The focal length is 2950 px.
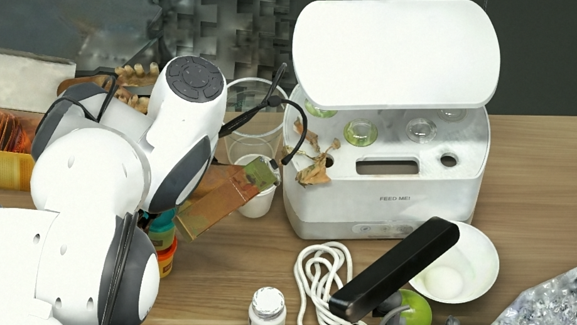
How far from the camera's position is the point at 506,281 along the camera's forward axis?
12.206 ft

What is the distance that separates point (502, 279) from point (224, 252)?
1.157 ft

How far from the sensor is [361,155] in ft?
11.954

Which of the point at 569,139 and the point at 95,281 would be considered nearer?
the point at 95,281

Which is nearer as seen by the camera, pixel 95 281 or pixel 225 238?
pixel 95 281

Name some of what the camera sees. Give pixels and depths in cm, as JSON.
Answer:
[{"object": "dried plant", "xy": [321, 168], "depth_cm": 362.2}, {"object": "white planter appliance", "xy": [336, 41], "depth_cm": 353.7}]

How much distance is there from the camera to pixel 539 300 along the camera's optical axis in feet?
12.124

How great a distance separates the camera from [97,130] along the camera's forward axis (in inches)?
120.71

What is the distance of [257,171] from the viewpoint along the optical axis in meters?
3.475

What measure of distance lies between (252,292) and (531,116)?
46.5cm

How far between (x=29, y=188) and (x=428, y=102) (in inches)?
22.50

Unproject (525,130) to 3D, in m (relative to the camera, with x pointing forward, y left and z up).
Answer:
(3.862, -0.310, 0.042)

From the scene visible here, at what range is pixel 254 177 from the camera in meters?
3.472

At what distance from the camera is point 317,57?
3.524m

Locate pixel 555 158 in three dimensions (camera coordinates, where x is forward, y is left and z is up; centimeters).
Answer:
(383.7, -34.7, 0.6)

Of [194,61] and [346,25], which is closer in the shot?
[194,61]

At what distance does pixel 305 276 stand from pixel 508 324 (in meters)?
0.262

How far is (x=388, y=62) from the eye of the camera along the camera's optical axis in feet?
11.555
